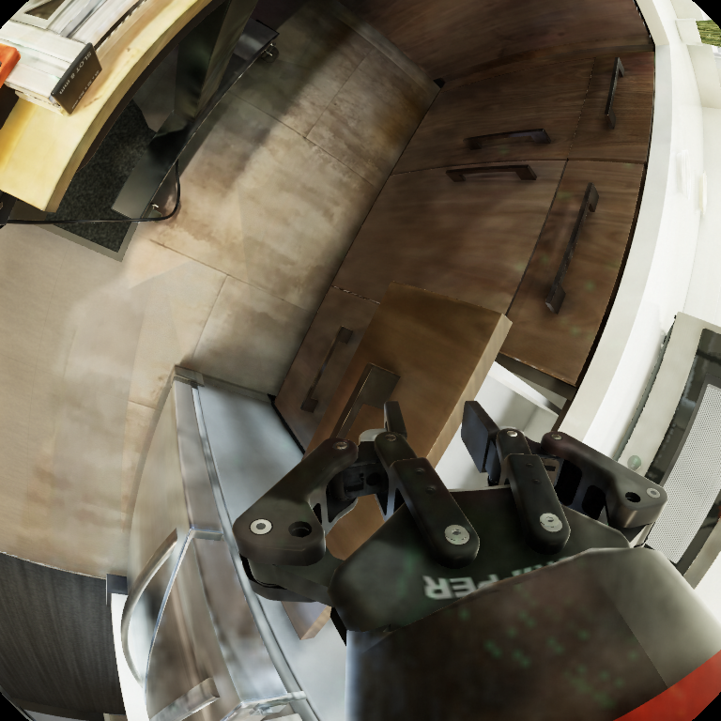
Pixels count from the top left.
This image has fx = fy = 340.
1. So how far away from us is the drawer at (631,99) in this picture in centimeters?
approximately 34.5 cm
2. From where the camera sits, does the spot at (285,421) lie nearer than the spot at (667,460)?
no
3. Please tell me the depth of the spot at (585,359) as seen from the camera. (Unit: centimeters)
approximately 37.0 cm
4. Camera distance of the spot at (358,243) in centimeters?
approximately 90.9 cm
5. What depth would a depth sensor at the camera report for the spot at (255,526) in centimeters?
approximately 7.6 cm
6. Estimate how far the spot at (280,536) lies from the drawer at (631,99) in the physical scene. (Unit: centimeters)
approximately 79.6 cm
